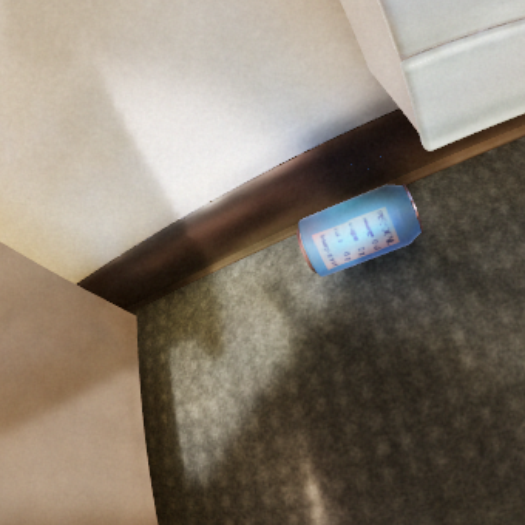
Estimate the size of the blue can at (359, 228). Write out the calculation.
Physical size: about 12.2 cm
Edge pixels: (301, 251), (416, 207)
Size in the image = sqrt((416 - 301)^2 + (251 - 207)^2) = 123 px
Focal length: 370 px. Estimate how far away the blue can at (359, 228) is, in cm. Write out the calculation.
Depth = focal length * physical size / size in the image = 370 * 12.2 / 123 = 36.7 cm
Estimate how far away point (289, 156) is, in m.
0.365
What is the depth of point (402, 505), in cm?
27.9
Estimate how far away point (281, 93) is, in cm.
30.1
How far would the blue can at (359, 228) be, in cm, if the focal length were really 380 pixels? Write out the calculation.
Depth = focal length * physical size / size in the image = 380 * 12.2 / 123 = 37.7 cm
